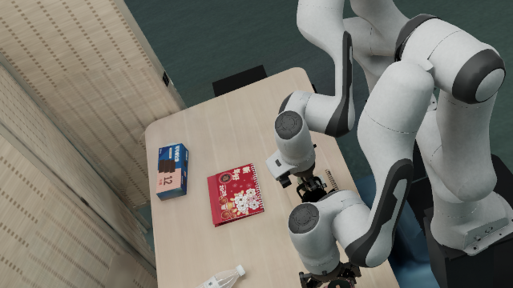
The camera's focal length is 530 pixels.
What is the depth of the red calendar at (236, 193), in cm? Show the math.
Physical size ≈ 17.5 cm
Opposite edges: (210, 202), (259, 187)
Size in the image = √((259 - 210)² + (202 - 187)²) = 51 px
Distance from the camera = focal length × physical size / size in the image = 530 × 17.5 / 51 = 181.9 cm
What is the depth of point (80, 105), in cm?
210.7
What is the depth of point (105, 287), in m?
1.90
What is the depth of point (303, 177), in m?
1.44
